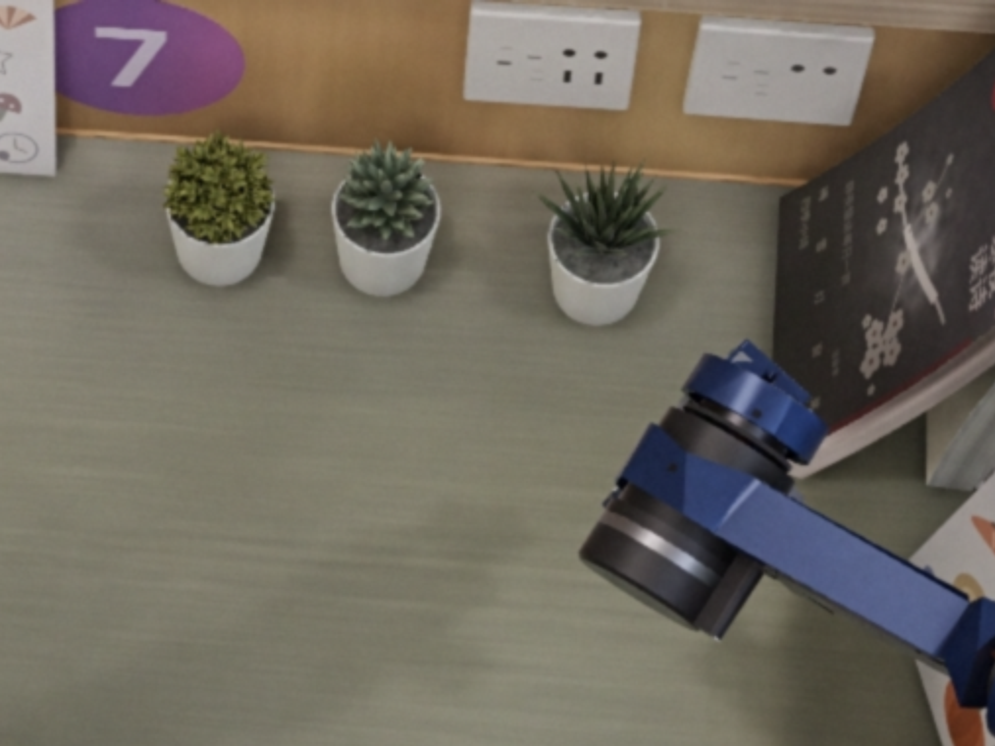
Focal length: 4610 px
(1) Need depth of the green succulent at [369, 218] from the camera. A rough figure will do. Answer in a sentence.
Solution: The distance between the lens and the green succulent at [369, 218] is 8 ft.
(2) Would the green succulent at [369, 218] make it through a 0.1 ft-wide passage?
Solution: no
